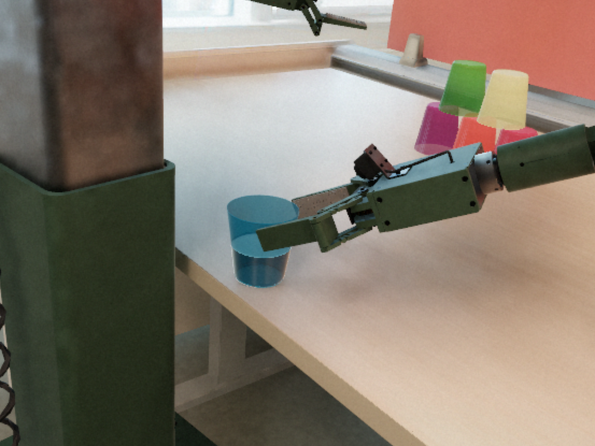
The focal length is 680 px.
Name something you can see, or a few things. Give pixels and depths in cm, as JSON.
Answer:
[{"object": "yellow plastic cup", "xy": [509, 116], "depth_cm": 107.7}, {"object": "green plastic cup", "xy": [465, 86], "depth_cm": 112.5}]

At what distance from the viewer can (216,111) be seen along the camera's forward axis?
137.3 cm

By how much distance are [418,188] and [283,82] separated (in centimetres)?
111.9

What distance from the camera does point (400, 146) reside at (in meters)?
1.243

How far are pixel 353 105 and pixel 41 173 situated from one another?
38.34 inches

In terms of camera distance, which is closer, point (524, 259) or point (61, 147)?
point (61, 147)

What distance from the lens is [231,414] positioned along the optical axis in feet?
5.395

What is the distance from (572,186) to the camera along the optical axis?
111.1cm

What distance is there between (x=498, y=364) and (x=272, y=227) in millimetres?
248

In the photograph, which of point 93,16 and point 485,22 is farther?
point 485,22

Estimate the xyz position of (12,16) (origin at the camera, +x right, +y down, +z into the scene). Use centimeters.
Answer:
(-24.5, -17.8, 57.8)

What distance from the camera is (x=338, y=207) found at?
0.620 meters

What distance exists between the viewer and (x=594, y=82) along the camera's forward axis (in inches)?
53.95

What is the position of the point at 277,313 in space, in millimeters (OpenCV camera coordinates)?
(-21, 92, 687)

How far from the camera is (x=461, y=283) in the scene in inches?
30.57

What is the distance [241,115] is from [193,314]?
2.512 feet

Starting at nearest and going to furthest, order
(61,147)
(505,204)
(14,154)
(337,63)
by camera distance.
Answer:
(61,147), (14,154), (505,204), (337,63)

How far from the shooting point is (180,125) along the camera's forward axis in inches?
49.80
